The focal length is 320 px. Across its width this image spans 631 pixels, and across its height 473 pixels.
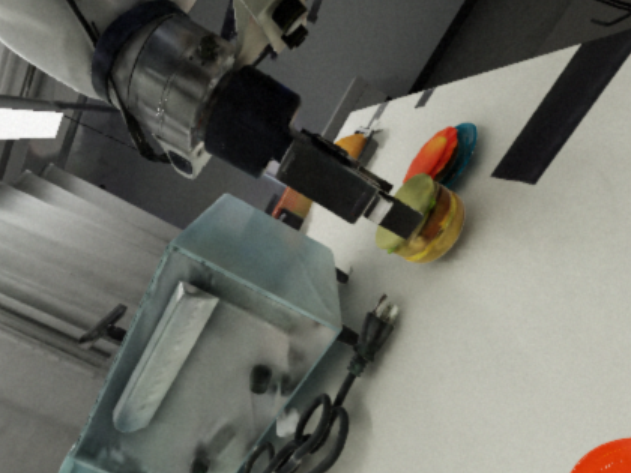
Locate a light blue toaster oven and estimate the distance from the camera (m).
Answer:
(242,367), 0.315 m

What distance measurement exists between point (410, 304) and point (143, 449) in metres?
0.338

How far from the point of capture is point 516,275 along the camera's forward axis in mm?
194

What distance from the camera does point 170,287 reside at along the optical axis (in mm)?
281

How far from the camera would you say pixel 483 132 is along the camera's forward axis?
0.303m

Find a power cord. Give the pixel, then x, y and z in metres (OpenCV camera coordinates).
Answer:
(364, 347), at (0.040, 0.093, 0.277)

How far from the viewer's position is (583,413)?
13.6 centimetres

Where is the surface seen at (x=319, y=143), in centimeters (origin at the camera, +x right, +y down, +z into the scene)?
(0.2, -7.0, 23.1)

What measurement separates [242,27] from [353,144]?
1.512ft

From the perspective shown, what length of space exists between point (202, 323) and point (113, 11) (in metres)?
0.245

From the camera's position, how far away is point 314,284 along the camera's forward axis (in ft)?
1.124

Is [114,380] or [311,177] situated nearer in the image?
[311,177]

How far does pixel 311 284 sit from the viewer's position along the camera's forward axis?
339 mm

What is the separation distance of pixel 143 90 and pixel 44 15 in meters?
0.070

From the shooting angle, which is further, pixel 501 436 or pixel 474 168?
pixel 474 168

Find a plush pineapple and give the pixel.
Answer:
[355, 144]

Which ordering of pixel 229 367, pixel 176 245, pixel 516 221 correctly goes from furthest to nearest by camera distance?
1. pixel 229 367
2. pixel 176 245
3. pixel 516 221

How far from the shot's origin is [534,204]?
207 mm

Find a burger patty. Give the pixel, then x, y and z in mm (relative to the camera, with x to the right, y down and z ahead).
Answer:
(434, 218), at (87, -14, 237)

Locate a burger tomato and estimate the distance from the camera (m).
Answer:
(439, 152), 0.305 m

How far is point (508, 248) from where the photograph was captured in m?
0.209

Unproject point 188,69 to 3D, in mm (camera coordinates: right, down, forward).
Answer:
(-82, -108, 193)
